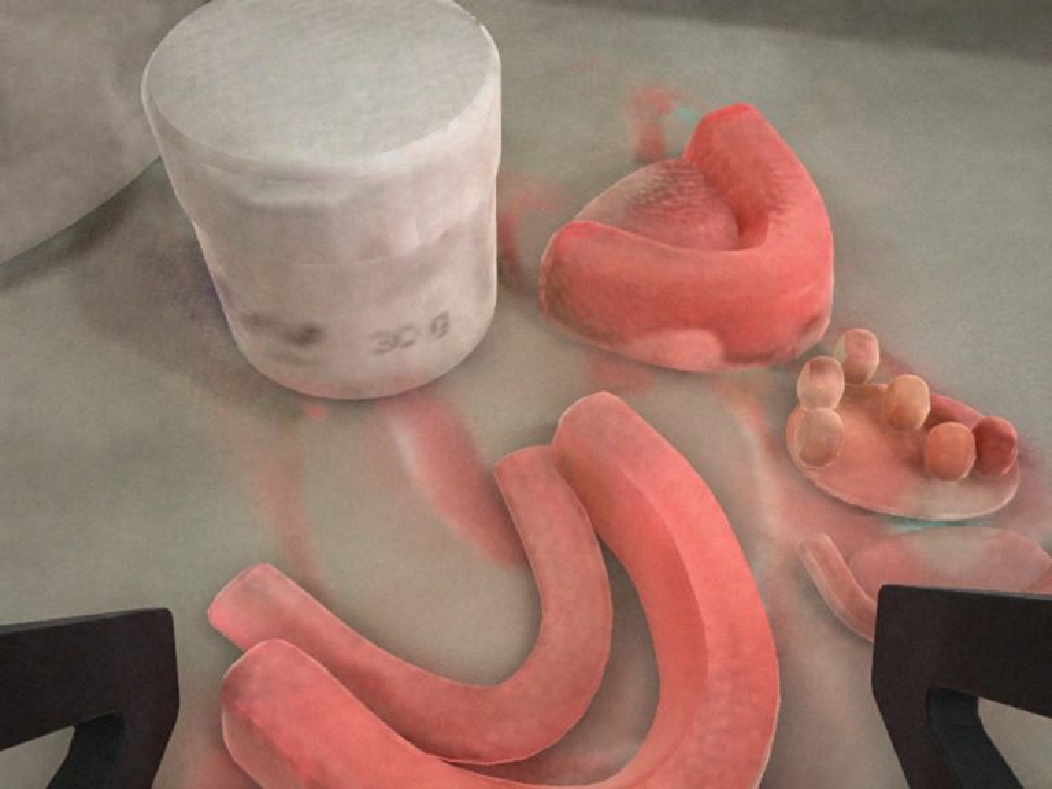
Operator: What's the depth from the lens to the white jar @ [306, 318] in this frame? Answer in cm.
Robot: about 13.3 cm
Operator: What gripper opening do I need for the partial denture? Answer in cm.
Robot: about 3.5 cm
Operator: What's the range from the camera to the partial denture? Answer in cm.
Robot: about 13.9 cm
